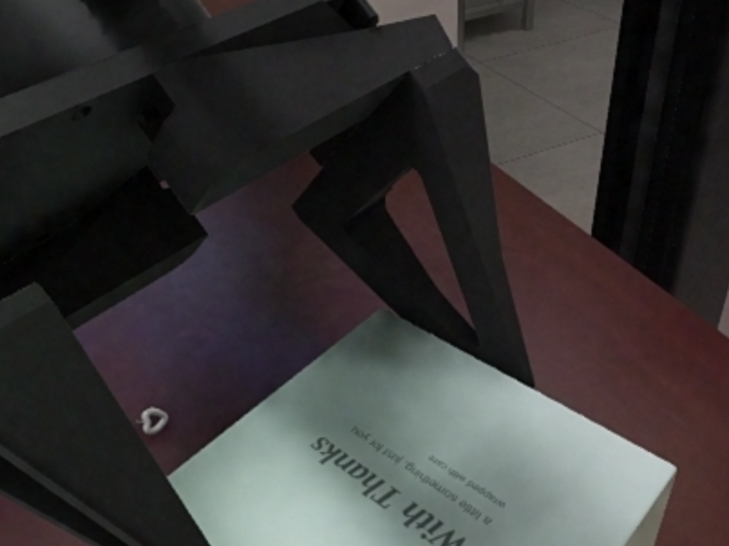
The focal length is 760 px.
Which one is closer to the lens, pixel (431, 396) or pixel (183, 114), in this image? Pixel (183, 114) is closer.
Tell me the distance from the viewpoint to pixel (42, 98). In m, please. The depth is 0.120 metres.
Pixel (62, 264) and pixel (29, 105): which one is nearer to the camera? Pixel (29, 105) is closer to the camera.
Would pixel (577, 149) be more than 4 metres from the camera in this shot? no
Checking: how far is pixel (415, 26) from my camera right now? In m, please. The camera is 0.167 metres from pixel (415, 26).
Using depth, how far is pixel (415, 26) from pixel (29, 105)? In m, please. About 0.085 metres apart.
